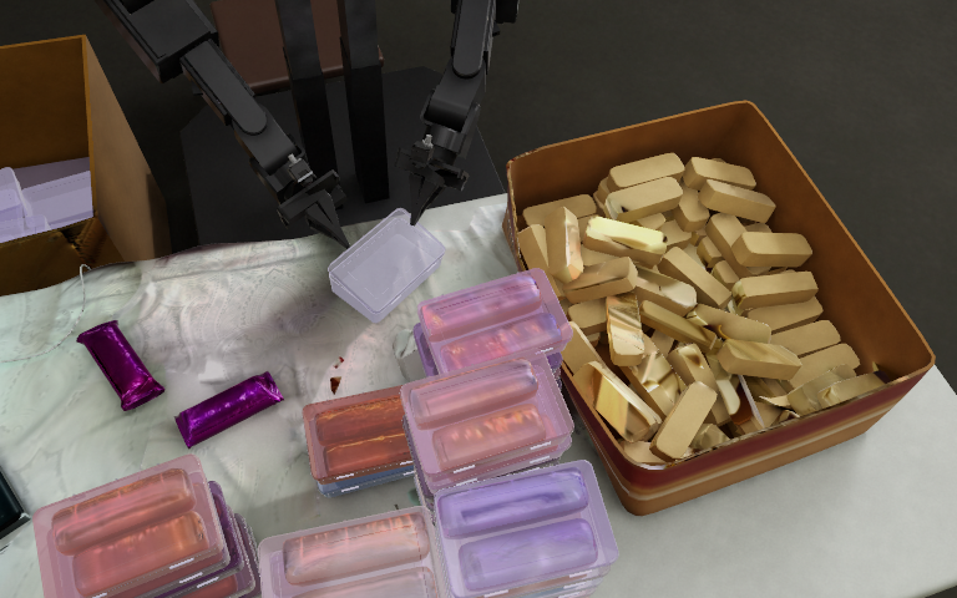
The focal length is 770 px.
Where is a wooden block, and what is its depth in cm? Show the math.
Position in the image: (774, 295)
Opposite edges: (732, 294), (817, 285)
Size in the image = sqrt((817 - 732)^2 + (294 - 285)^2) = 85 px
Actual size ≈ 11.8 cm
Distance from the camera = focal length * actual size / size in the image = 770 * 11.8 / 85 = 106.9 cm
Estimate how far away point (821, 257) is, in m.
1.108
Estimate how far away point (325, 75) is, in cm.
172.3
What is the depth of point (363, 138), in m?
1.377
